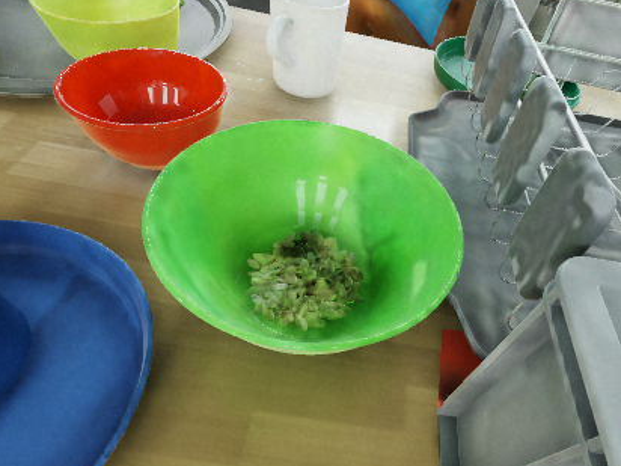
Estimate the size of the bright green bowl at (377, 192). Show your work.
Real size ~ 15.7 cm
Opposite edges: (143, 236), (462, 236)
Size in the image = 462 - 143 = 319 px
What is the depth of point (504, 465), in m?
0.149
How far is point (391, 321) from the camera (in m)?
0.199
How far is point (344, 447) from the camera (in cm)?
19.0
